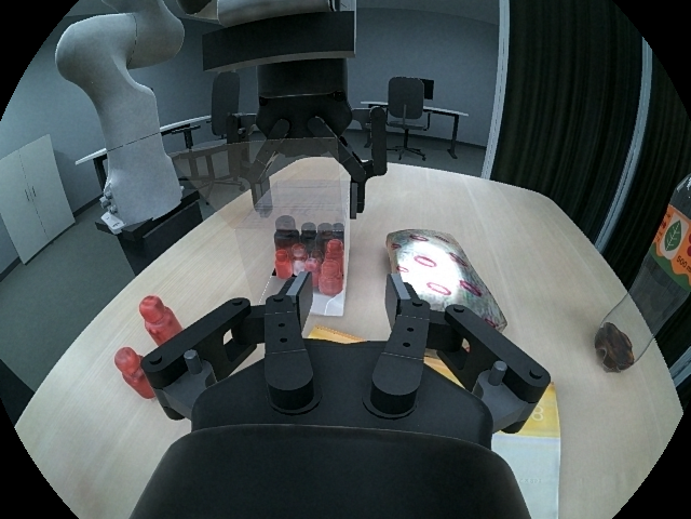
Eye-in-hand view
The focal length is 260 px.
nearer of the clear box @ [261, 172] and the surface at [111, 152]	The clear box @ [261, 172].
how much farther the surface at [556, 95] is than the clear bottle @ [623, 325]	10.5 inches.
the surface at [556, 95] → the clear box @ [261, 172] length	29.1 inches.
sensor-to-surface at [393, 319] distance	4.9 inches.
